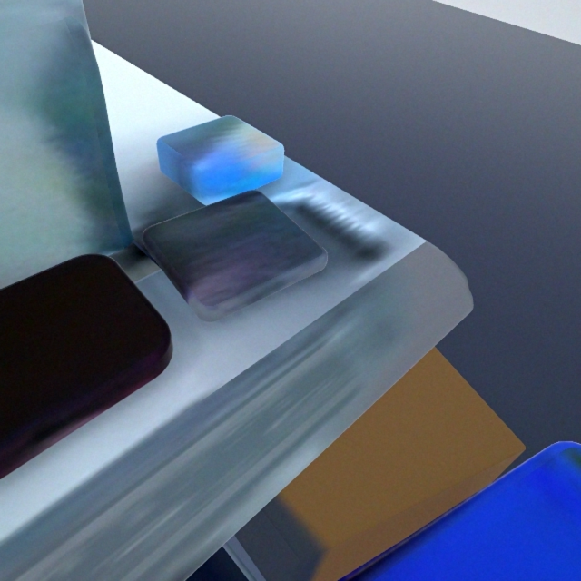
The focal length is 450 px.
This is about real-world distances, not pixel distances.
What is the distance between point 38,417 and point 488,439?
0.621m

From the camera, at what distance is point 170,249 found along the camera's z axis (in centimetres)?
24.5

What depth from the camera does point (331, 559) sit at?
0.580 metres

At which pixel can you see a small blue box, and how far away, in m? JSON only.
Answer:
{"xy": [228, 146], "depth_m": 0.299}

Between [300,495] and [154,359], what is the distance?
441 mm

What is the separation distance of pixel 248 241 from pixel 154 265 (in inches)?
2.10

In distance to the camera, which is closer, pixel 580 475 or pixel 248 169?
pixel 248 169

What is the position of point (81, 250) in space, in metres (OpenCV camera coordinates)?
(-0.111, -0.021, 0.239)

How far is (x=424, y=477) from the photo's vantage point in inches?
23.27

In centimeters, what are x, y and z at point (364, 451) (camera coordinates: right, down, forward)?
(10.0, 21.8, 60.9)

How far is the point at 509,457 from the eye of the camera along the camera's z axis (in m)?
0.624

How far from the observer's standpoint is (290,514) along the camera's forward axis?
0.546 meters

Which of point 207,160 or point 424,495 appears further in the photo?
point 424,495

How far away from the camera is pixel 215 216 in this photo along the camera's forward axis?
26.9 cm

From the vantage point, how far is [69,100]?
0.189 meters

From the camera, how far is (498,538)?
0.390 meters

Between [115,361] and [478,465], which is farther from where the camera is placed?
[478,465]
